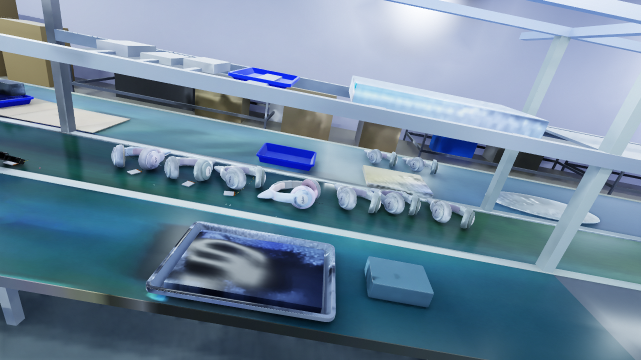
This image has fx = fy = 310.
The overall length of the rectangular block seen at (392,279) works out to 174 mm.
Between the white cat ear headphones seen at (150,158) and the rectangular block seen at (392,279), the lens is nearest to the rectangular block.
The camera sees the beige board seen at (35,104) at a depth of 1658 mm.
